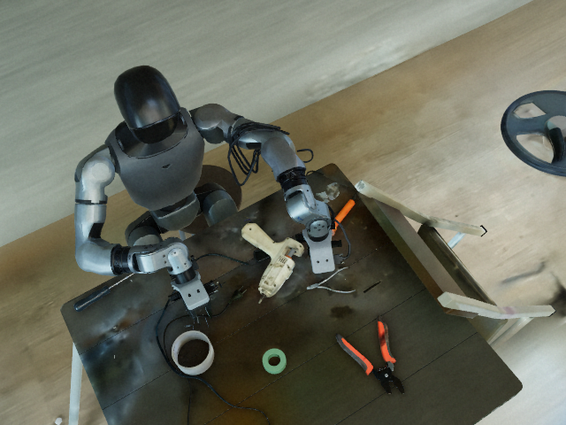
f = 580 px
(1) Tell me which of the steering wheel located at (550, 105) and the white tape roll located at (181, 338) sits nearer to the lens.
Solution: The nearer to the camera, of the steering wheel located at (550, 105) and the white tape roll located at (181, 338), is the white tape roll.
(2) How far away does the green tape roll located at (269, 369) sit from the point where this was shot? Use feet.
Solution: The scene depth at the green tape roll located at (269, 369) is 4.1ft.
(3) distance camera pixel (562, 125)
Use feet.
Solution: The range from the camera to pixel (562, 125) is 8.1ft.
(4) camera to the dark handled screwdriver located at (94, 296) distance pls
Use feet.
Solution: From the lens, the dark handled screwdriver located at (94, 296) is about 4.5ft away.
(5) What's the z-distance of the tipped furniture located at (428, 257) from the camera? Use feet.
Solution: From where the picture was taken, the tipped furniture located at (428, 257) is about 4.5ft away.
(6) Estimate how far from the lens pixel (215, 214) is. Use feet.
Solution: The scene depth at pixel (215, 214) is 5.5ft.
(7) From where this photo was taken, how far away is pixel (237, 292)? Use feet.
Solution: The distance between the lens and pixel (237, 292) is 4.5ft.
